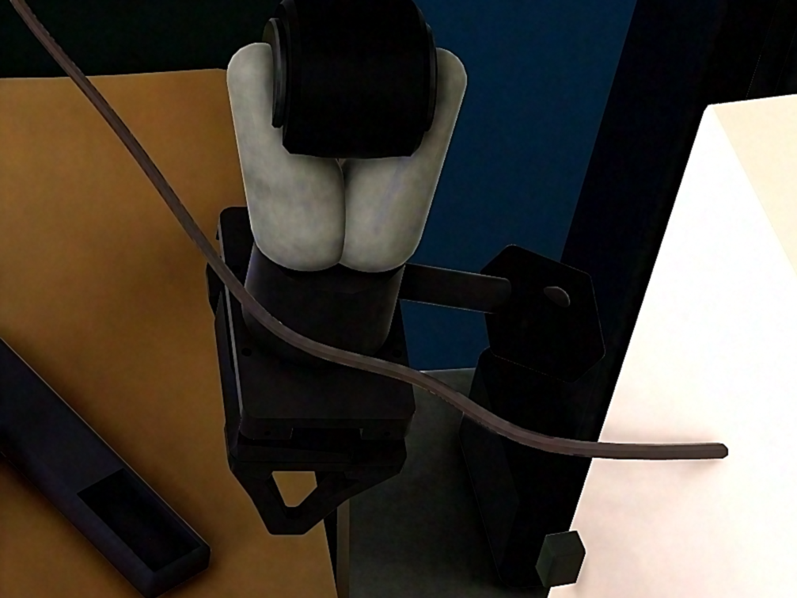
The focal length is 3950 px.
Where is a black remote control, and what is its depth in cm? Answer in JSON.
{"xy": [38, 421], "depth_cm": 170.4}
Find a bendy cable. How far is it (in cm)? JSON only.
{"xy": [161, 187], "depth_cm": 141.6}
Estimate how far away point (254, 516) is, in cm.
170.3
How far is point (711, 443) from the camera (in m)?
1.106
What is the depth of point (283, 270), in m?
1.437
